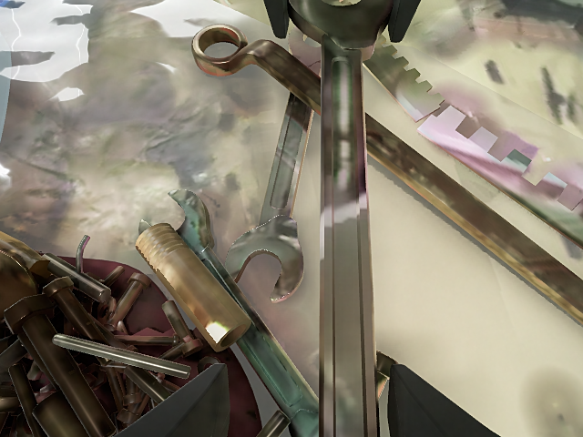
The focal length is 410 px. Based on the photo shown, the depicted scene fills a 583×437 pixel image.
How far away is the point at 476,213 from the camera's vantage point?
17.3 cm

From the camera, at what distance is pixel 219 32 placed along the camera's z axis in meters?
0.226

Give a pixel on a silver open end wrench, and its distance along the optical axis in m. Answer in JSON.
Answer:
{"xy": [343, 226], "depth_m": 0.097}

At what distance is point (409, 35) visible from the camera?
0.757 feet

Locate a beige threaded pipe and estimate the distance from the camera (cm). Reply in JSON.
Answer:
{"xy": [196, 295], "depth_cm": 15.2}

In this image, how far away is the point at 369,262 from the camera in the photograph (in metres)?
0.092

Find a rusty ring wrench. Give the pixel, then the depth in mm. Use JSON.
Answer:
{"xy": [404, 164], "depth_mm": 180}

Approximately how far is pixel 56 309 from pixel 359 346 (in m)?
0.127

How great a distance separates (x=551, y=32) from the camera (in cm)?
22.7

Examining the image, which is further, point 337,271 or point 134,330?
point 134,330

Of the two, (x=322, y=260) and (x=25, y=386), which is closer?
(x=322, y=260)

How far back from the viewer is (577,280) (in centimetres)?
16.4

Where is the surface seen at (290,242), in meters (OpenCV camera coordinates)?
(0.000, 0.010, 0.179)

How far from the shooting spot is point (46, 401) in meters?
0.131

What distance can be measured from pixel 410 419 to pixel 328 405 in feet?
0.054

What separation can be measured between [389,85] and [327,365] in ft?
0.560

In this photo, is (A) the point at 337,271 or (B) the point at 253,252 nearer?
(A) the point at 337,271

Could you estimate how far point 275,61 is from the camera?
0.197m

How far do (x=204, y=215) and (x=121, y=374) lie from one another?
0.069 m

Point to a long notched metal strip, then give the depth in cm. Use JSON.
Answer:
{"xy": [441, 134], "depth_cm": 20.2}

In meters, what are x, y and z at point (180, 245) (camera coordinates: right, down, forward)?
(-0.043, 0.011, 0.165)

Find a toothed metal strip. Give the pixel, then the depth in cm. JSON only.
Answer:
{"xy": [398, 89], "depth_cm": 21.3}
